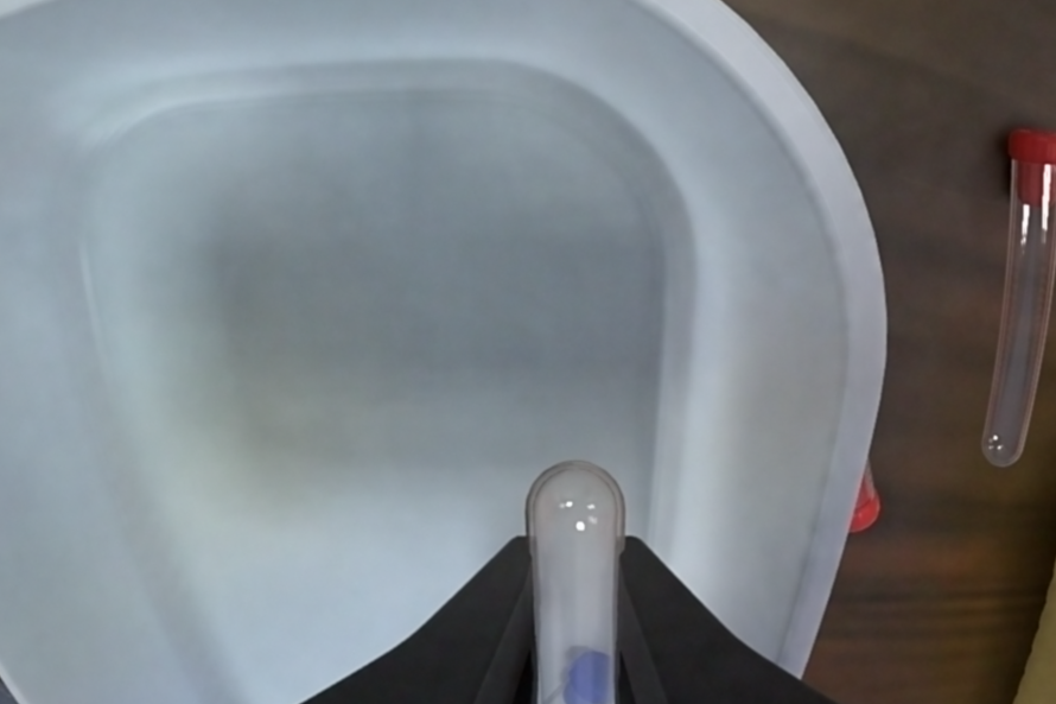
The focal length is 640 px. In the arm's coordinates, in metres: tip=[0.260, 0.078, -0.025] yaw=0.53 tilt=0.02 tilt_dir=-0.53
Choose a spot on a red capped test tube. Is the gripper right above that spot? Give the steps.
Red capped test tube: pixel (1026, 315)
Where the gripper would land: (575, 397)
Offset right in the picture ≈ 0.099 m
Offset up in the picture ≈ 0.021 m
Picture right, in the arm's axes = (cos(yaw), sin(yaw)) = (cos(0.53), sin(0.53)) = (0.863, 0.506)
Picture up, in the arm's axes = (-sin(yaw), cos(yaw)) = (-0.506, 0.863)
Move = offset right × picture right + offset up × picture up = 0.099 × (0.863, 0.506) + 0.021 × (-0.506, 0.863) = (0.075, 0.068) m
Target = tip + move = (0.260, 0.078) + (0.075, 0.068) = (0.335, 0.146) m
Length of the move = √(0.075² + 0.068²) = 0.101 m
Lined up (within 0.02 m)? 0.101 ≥ 0.02, so no
